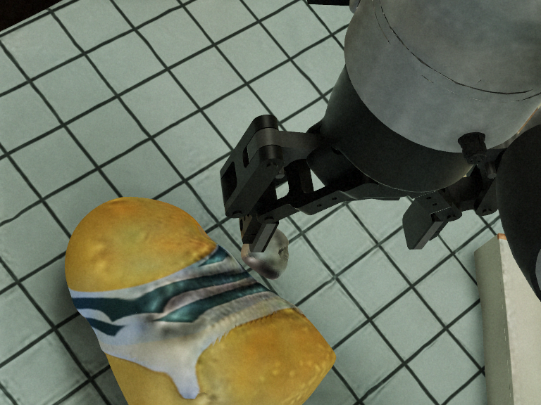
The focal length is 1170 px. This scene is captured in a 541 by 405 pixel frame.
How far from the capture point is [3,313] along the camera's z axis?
703 mm

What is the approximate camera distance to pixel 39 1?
112.2 centimetres

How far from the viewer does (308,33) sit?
895mm

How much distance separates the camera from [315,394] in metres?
0.76

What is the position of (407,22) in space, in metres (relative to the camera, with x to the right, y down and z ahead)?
(0.052, -0.069, 0.446)

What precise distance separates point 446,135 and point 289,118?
15.03 inches

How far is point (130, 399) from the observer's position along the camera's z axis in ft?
2.11

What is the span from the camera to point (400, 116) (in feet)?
1.57

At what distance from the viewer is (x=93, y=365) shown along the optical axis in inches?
27.93

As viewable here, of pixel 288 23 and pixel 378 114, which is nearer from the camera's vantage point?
pixel 378 114

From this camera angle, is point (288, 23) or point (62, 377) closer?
point (62, 377)

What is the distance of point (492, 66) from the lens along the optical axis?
17.33 inches

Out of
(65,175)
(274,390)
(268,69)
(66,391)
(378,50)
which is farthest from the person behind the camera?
(268,69)

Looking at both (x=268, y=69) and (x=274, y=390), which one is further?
(x=268, y=69)

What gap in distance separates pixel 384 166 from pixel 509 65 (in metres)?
0.09

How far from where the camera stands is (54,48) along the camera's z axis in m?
0.80

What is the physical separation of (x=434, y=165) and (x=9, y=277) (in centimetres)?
31.5

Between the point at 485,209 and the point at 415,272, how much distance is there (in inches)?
8.71

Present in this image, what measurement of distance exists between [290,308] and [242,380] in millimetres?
66

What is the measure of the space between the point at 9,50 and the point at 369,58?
38.4 cm

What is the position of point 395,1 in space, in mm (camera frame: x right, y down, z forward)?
(48, -77, 449)

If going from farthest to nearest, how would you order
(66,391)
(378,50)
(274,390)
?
(66,391), (274,390), (378,50)

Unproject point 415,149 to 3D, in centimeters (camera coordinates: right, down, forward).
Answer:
(6.2, -2.3, 50.1)
